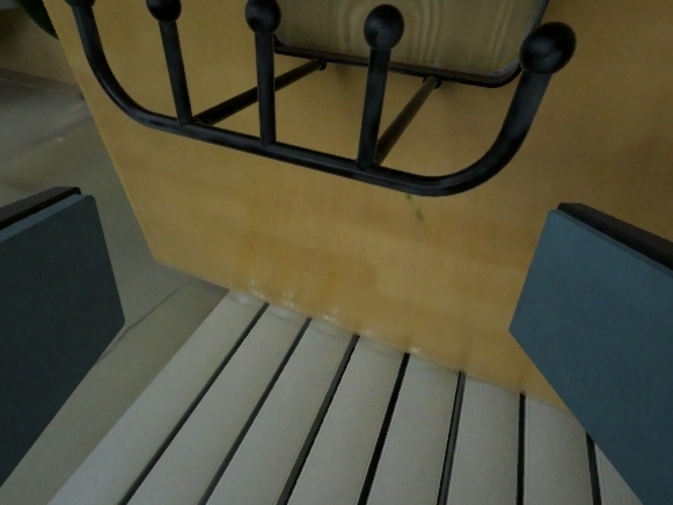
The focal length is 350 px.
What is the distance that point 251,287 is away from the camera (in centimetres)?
57.6

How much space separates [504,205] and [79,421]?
641 millimetres

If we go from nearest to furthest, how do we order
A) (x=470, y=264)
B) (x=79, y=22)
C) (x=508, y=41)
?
(x=79, y=22) < (x=508, y=41) < (x=470, y=264)

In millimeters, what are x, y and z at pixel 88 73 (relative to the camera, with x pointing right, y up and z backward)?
(-309, 221, -421)

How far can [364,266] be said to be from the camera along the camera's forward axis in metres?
0.445

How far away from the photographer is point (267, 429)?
0.429m

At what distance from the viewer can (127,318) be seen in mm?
649

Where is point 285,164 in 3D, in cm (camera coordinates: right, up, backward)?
(-6.0, 9.9, -39.4)

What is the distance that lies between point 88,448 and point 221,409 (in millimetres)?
223

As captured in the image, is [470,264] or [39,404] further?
[470,264]

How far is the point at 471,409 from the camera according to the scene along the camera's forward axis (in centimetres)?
46.6

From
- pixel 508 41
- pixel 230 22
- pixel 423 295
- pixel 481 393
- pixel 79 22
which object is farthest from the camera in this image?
pixel 481 393

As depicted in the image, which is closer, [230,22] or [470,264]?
[230,22]

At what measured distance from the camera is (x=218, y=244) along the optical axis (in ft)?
1.761

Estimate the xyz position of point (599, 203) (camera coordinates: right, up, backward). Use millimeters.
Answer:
(212, 40, -299)

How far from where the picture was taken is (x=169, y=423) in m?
0.433

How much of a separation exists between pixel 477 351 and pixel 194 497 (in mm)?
372

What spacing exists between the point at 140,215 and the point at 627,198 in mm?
625

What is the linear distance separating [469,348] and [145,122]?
1.441 feet

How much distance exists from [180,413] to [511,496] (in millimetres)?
396

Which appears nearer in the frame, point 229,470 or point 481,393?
point 229,470

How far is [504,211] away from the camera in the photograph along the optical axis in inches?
13.13

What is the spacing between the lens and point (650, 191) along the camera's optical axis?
28.0 centimetres
